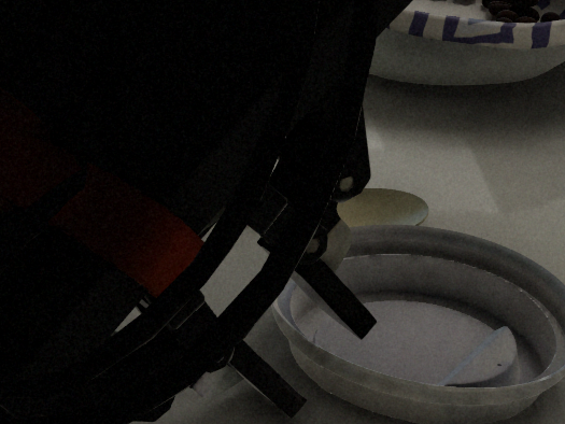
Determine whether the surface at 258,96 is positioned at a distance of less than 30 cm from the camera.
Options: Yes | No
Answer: No
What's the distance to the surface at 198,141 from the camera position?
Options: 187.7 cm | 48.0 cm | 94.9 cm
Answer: 48.0 cm
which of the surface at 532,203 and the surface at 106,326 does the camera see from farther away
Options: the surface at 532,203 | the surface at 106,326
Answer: the surface at 532,203
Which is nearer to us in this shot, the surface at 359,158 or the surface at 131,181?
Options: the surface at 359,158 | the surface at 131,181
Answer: the surface at 131,181
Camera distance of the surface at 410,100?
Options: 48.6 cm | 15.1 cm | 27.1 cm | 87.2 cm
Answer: 87.2 cm
